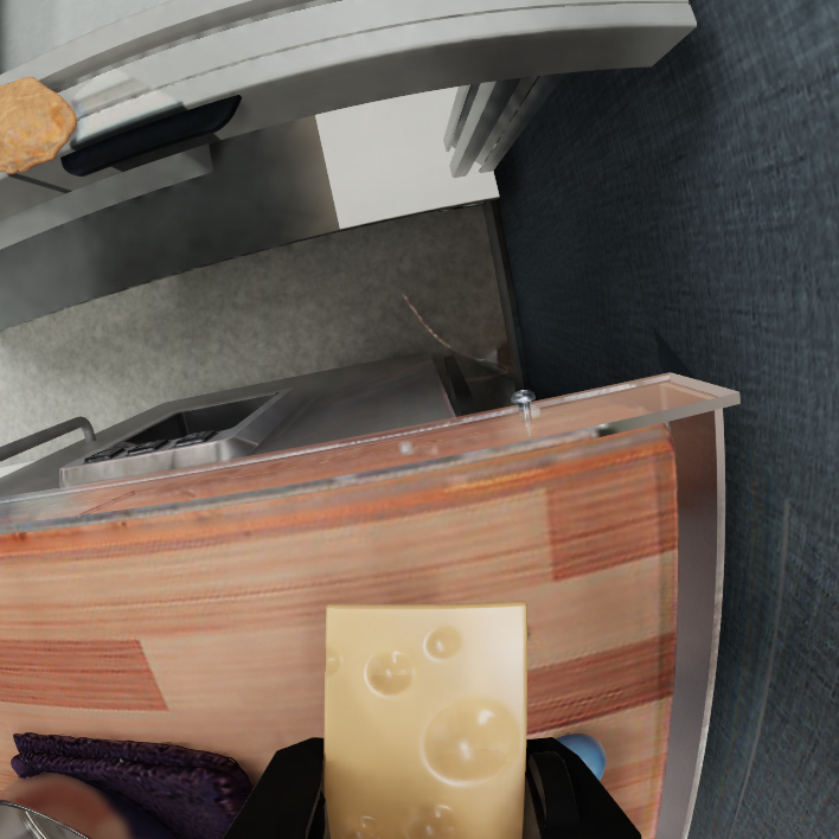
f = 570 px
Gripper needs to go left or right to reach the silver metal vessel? left
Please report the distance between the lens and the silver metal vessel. 13.2 centimeters
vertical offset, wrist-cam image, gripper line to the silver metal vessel down by 7.1 centimeters
